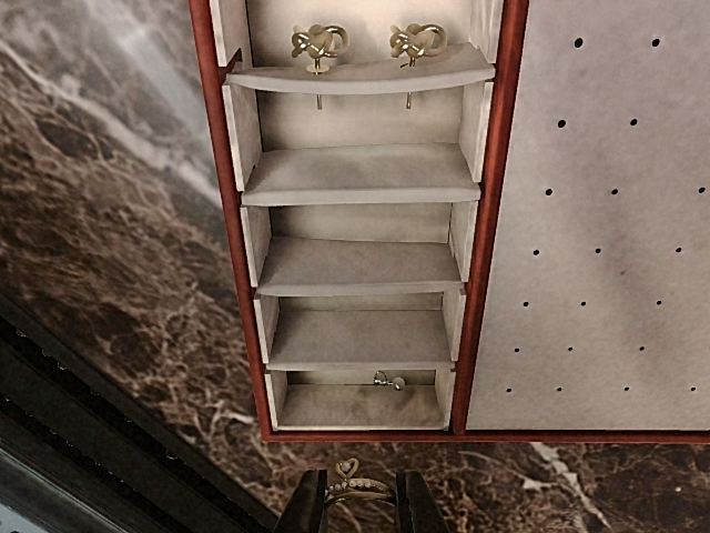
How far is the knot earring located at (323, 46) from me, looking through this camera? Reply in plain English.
8.0 cm, roughly.
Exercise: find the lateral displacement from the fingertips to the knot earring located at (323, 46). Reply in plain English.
Estimate: 0.8 cm left.
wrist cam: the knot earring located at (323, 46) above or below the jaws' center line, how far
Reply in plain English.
Looks like 9.1 cm up.
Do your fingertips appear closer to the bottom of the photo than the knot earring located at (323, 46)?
Yes.
